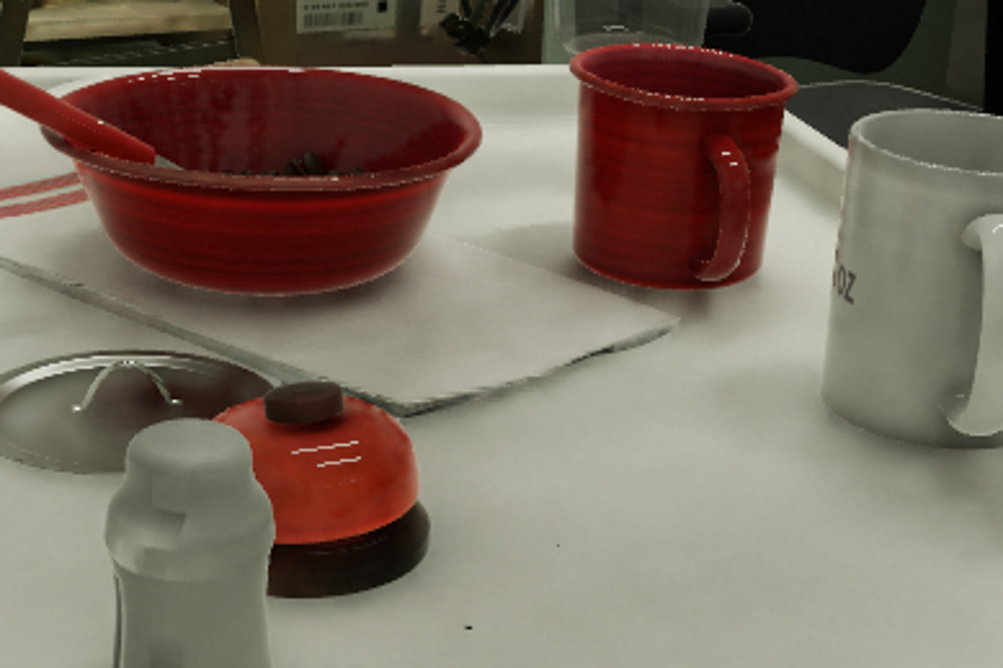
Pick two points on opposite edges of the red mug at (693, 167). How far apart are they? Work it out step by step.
True size ≈ 8.0 cm
Edges: (574, 167), (775, 167)
Size in pixels = 775 - 574 = 201 px
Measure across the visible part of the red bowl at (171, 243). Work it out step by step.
True size ≈ 13.3 cm
Edges: (79, 180), (448, 180)
Size in pixels = 448 - 79 = 369 px
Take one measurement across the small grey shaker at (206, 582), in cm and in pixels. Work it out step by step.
True size ≈ 3.5 cm
Edges: (114, 582), (268, 582)
Size in pixels = 268 - 114 = 154 px
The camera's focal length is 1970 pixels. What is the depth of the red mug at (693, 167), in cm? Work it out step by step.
Depth = focal length · true size / size in pixels = 1970 · 8.0 / 201 = 78.4 cm
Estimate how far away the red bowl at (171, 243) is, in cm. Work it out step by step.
Depth = focal length · true size / size in pixels = 1970 · 13.3 / 369 = 71.0 cm
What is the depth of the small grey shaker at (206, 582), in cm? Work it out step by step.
Depth = focal length · true size / size in pixels = 1970 · 3.5 / 154 = 44.8 cm
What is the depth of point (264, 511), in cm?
45.8
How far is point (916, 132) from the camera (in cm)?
69.2
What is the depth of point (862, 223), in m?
0.65
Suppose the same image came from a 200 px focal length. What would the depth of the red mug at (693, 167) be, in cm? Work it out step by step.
Depth = focal length · true size / size in pixels = 200 · 8.0 / 201 = 8.0 cm
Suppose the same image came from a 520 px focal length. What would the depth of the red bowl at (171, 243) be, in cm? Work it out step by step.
Depth = focal length · true size / size in pixels = 520 · 13.3 / 369 = 18.7 cm
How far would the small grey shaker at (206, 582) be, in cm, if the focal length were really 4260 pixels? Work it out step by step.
Depth = focal length · true size / size in pixels = 4260 · 3.5 / 154 = 96.8 cm
